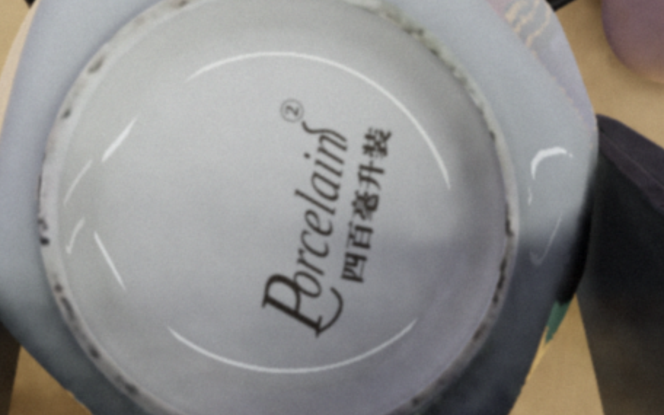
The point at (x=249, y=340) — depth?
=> The point at (x=249, y=340) sits about 11.0 centimeters away.
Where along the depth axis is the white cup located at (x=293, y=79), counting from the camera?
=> 10.7 centimeters or so.
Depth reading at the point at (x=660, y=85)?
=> The camera is 47.2 centimeters from the point at (x=660, y=85).
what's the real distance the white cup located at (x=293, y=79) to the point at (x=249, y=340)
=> Straight line: 2.6 centimeters.
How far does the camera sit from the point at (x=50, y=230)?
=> I'd estimate 10.6 centimeters.
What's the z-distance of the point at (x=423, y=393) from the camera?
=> Roughly 10.7 centimeters from the viewpoint.
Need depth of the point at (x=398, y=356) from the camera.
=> 10.9 centimeters from the camera.
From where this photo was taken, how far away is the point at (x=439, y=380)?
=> Looks like 10.7 centimeters.
